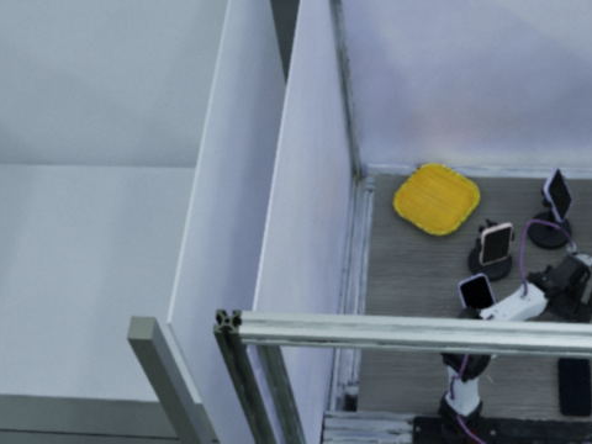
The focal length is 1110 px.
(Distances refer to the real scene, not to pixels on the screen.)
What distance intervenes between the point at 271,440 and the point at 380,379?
0.703m

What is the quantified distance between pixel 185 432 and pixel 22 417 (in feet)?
2.762

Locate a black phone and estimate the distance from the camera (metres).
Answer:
(581, 397), 2.610 metres

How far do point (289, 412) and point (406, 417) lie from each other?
2.508 ft

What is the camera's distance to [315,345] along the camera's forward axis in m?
1.707

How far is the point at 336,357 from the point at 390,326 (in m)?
1.131

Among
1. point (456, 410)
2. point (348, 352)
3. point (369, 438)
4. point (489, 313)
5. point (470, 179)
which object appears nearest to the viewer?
point (489, 313)

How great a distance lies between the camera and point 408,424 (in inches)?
103.86

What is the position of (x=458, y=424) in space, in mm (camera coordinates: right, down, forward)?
(372, 465, 2533)

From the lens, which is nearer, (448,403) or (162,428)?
(448,403)

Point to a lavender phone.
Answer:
[560, 210]

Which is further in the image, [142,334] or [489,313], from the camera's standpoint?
[489,313]

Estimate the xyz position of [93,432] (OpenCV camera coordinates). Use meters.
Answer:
(-0.494, 0.512, 2.720)

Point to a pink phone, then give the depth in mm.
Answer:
(490, 239), 2661 mm

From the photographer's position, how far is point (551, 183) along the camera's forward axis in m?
2.669

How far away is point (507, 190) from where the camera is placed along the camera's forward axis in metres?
2.974

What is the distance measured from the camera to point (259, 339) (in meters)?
1.721

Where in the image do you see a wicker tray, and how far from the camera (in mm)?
[438,202], 2974 mm

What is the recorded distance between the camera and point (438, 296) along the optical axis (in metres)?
2.820

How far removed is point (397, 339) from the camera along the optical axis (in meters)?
1.661

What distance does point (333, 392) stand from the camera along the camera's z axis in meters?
2.746
